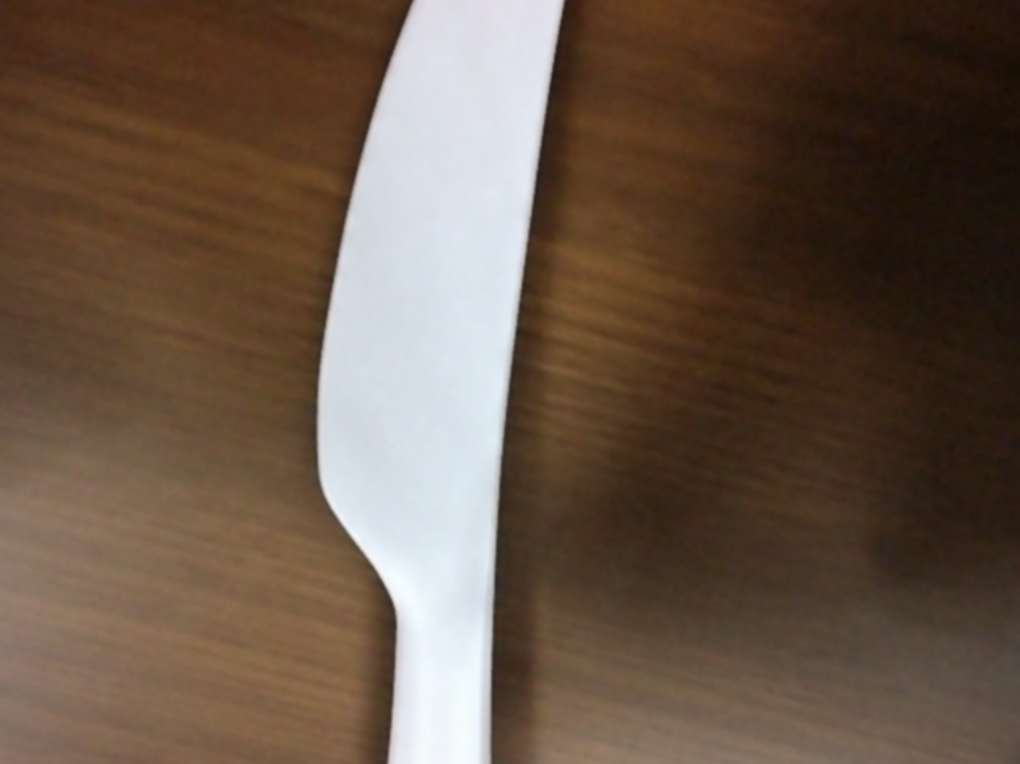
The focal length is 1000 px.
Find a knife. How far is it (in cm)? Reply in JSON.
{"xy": [448, 102], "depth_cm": 10.3}
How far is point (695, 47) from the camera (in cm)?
10.3
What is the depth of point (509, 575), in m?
0.12
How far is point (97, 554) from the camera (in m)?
0.12
